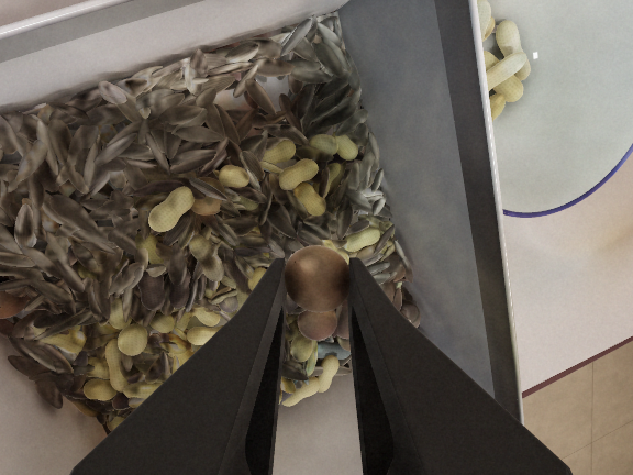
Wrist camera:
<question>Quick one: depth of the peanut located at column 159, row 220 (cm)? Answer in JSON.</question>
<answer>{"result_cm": 17}</answer>
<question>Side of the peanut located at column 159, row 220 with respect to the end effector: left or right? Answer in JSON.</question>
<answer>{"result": "left"}</answer>
